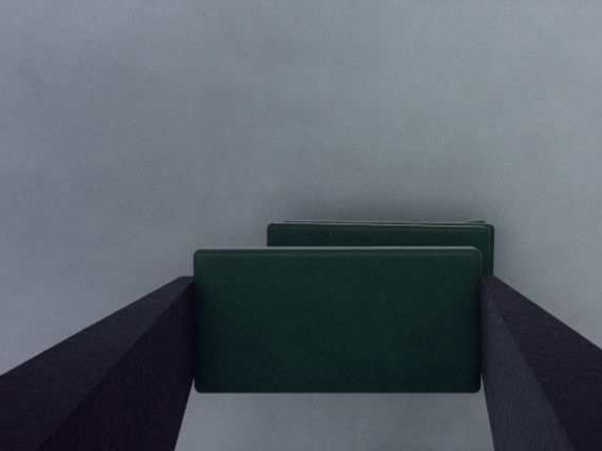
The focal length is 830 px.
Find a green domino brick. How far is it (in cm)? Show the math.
Pixel: (299, 321)
Edge pixels: (194, 319), (480, 319)
Size in pixels = 480 − 194 = 286 px
True size ≈ 4.2 cm
Distance from the camera = focal length × true size ÷ size in pixels = 830 × 4.2 ÷ 286 = 12.2 cm
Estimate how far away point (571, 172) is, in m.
0.176
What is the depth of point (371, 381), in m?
0.120
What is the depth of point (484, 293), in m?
0.117
